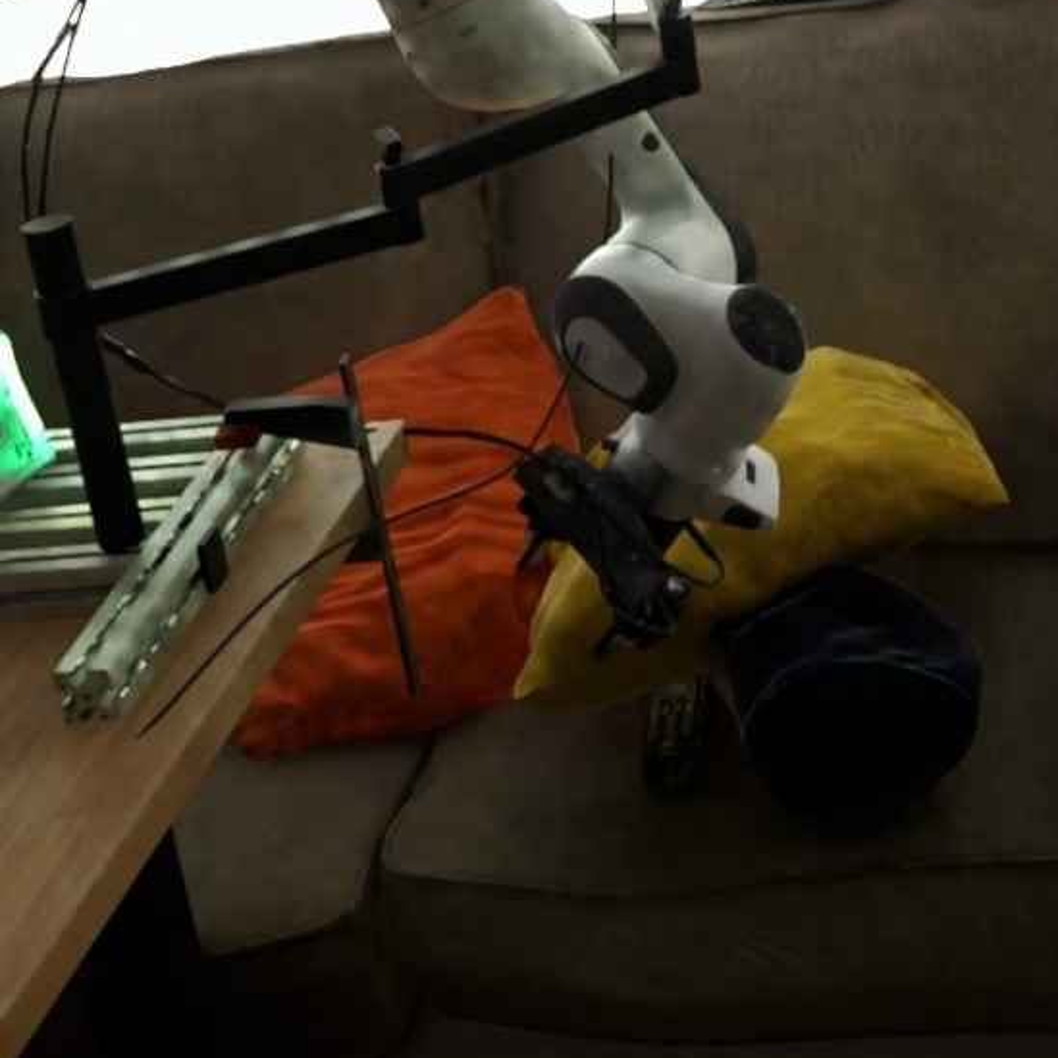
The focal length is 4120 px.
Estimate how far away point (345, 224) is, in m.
2.719
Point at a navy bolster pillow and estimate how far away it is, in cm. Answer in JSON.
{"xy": [841, 660], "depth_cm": 306.0}
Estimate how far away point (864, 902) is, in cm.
310.3
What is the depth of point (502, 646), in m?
3.427
